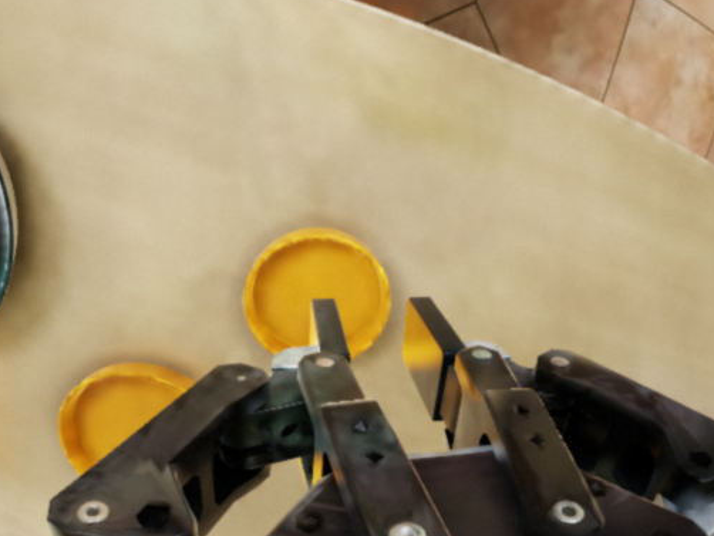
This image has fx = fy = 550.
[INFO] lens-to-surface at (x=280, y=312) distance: 23.1 centimeters
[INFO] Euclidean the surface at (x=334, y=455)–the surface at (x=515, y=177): 16.6 centimeters
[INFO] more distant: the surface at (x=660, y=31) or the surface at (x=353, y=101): The surface at (x=660, y=31)
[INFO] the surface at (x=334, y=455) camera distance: 8.8 centimeters
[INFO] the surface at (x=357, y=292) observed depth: 23.1 centimeters
